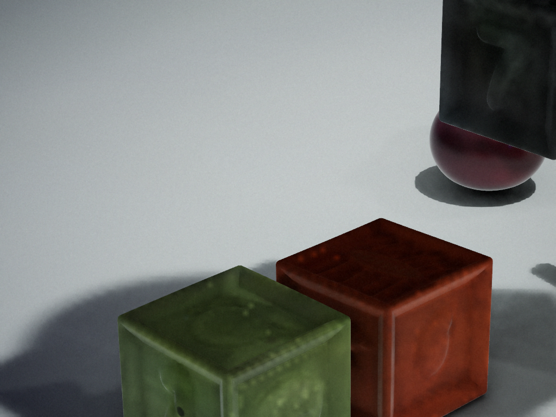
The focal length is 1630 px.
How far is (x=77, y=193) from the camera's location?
0.76m

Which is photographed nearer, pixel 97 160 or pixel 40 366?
pixel 40 366

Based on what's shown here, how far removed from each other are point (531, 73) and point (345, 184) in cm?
21.3

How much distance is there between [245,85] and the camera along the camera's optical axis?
89.5 centimetres

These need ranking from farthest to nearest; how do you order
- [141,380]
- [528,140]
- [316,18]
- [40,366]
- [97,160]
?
[316,18]
[97,160]
[40,366]
[528,140]
[141,380]

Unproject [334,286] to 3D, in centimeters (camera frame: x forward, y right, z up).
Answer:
(54.6, 1.9, -2.6)

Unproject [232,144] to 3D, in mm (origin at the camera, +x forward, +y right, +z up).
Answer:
(814, -23, 32)

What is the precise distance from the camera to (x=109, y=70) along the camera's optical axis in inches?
36.29

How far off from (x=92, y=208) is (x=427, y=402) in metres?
0.23

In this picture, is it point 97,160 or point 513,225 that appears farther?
point 97,160

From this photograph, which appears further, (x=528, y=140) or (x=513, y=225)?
(x=513, y=225)

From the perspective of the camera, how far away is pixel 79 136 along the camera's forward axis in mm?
828

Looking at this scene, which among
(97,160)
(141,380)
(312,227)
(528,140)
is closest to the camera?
(141,380)

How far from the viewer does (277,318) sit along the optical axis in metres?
0.53

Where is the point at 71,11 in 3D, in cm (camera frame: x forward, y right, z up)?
(102.9, -13.0, 12.4)

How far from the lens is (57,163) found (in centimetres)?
79.4

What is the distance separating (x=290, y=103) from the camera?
0.87 metres

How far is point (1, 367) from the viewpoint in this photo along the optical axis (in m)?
0.61

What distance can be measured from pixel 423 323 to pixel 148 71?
40.4cm

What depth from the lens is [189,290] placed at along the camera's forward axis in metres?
0.54

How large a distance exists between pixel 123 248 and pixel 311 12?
1.174ft

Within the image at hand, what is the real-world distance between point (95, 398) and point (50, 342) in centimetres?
4.8

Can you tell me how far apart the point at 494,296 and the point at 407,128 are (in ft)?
0.63
